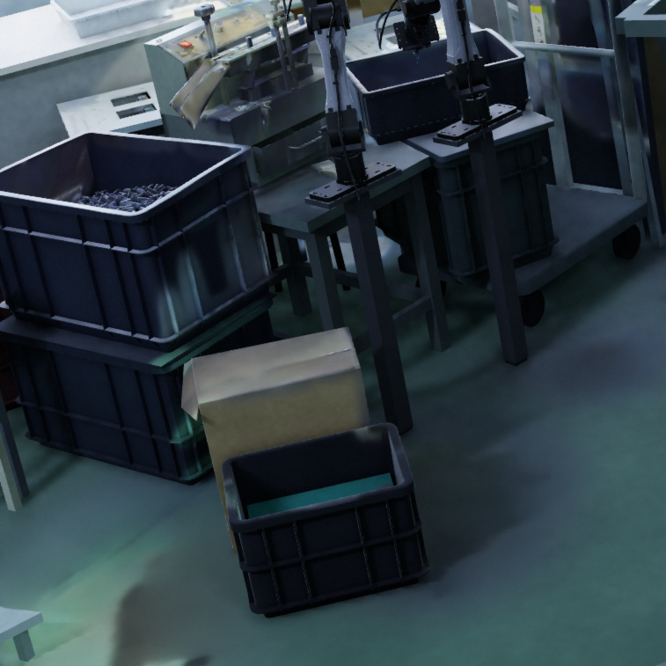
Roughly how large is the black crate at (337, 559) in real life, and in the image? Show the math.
Physical size ≈ 34.9 cm
Opposite edges: (235, 541), (415, 499)
Size in pixels = √((415 − 235)² + (541 − 499)²) = 185 px
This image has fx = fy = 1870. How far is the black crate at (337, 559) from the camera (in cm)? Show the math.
Depth = focal length × physical size / size in pixels = 1870 × 34.9 / 185 = 352.8 cm
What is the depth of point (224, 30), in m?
4.446
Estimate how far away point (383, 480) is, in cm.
378.6
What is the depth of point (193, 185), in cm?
401.4
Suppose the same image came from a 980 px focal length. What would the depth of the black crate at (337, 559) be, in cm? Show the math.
Depth = focal length × physical size / size in pixels = 980 × 34.9 / 185 = 184.9 cm
